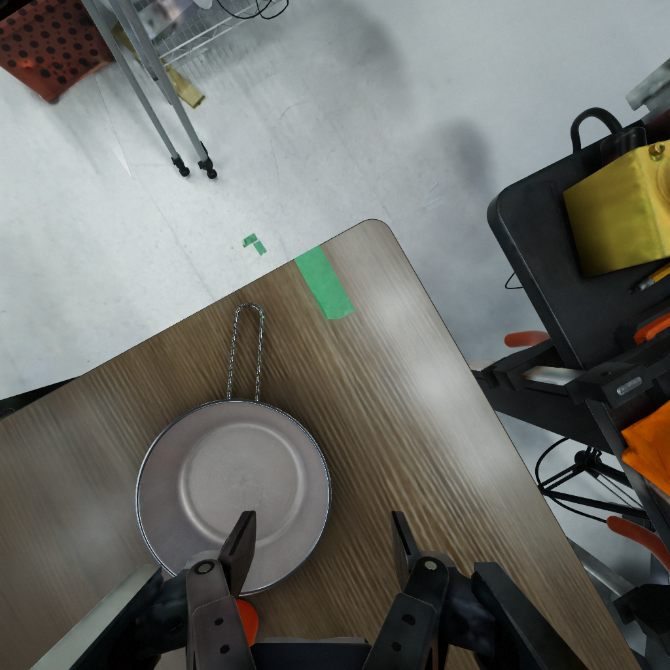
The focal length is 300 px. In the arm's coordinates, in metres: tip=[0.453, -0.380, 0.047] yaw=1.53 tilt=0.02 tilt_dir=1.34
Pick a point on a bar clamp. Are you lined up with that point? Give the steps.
Bar clamp: pixel (648, 359)
Spot straight below the gripper: (324, 477)
Offset right in the picture ~ 0.223 m
Offset up in the picture ~ 0.085 m
Picture right, in the arm's axes = (cos(yaw), sin(yaw)) = (cos(1.53), sin(1.53)) = (0.041, 0.999)
Picture up, in the arm's axes = (-sin(yaw), cos(yaw)) = (-0.999, 0.041)
Move = offset right * picture right + offset up * picture up = 0.223 * (0.041, 0.999) + 0.085 * (-0.999, 0.041) = (-0.076, 0.226) m
Goal = tip + move = (0.453, -0.380) + (-0.076, 0.226) = (0.377, -0.154) m
Distance to move = sqrt((-0.076)**2 + 0.226**2) = 0.238 m
Lined up (within 0.02 m)? 0.238 >= 0.02, so no
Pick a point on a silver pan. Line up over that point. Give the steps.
Silver pan: pixel (269, 445)
Spot straight below the gripper: (324, 477)
Offset right in the picture ~ -0.044 m
Offset up in the picture ~ 0.015 m
Picture right, in the arm's axes = (cos(yaw), sin(yaw)) = (cos(1.53), sin(1.53)) = (0.041, 0.999)
Picture up, in the arm's axes = (-sin(yaw), cos(yaw)) = (-0.999, 0.041)
Move = offset right * picture right + offset up * picture up = -0.044 * (0.041, 0.999) + 0.015 * (-0.999, 0.041) = (-0.017, -0.043) m
Goal = tip + move = (0.453, -0.380) + (-0.017, -0.043) = (0.436, -0.423) m
Distance to move = sqrt((-0.017)**2 + (-0.043)**2) = 0.046 m
Already lined up (within 0.02 m)? 0.046 >= 0.02, so no
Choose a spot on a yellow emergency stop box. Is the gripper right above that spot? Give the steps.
Yellow emergency stop box: pixel (606, 232)
Spot straight below the gripper: (324, 477)
Offset right in the picture ~ 0.203 m
Offset up in the picture ~ 0.176 m
Picture right, in the arm's axes = (cos(yaw), sin(yaw)) = (cos(1.53), sin(1.53)) = (0.041, 0.999)
Picture up, in the arm's axes = (-sin(yaw), cos(yaw)) = (-0.999, 0.041)
Move = offset right * picture right + offset up * picture up = 0.203 * (0.041, 0.999) + 0.176 * (-0.999, 0.041) = (-0.168, 0.210) m
Goal = tip + move = (0.453, -0.380) + (-0.168, 0.210) = (0.285, -0.170) m
Distance to move = sqrt((-0.168)**2 + 0.210**2) = 0.269 m
Lined up (within 0.02 m)? 0.269 >= 0.02, so no
